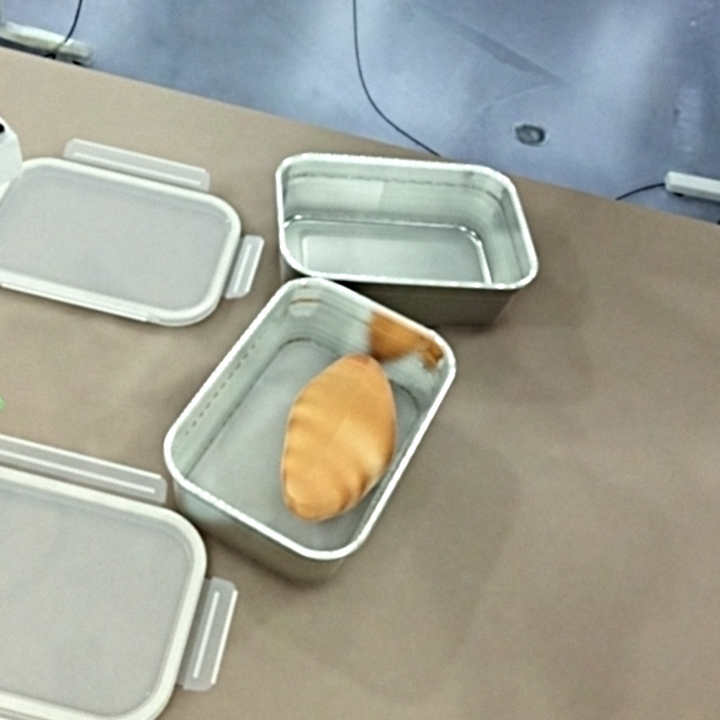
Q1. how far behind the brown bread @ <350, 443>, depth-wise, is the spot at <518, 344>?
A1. 14.2cm.

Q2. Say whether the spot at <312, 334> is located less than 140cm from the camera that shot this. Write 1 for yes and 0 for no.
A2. 1

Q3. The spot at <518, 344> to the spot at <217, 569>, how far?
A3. 29.1cm.

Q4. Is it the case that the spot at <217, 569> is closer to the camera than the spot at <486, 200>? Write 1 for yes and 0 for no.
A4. 1

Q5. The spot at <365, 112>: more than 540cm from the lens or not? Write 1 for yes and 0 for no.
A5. 0

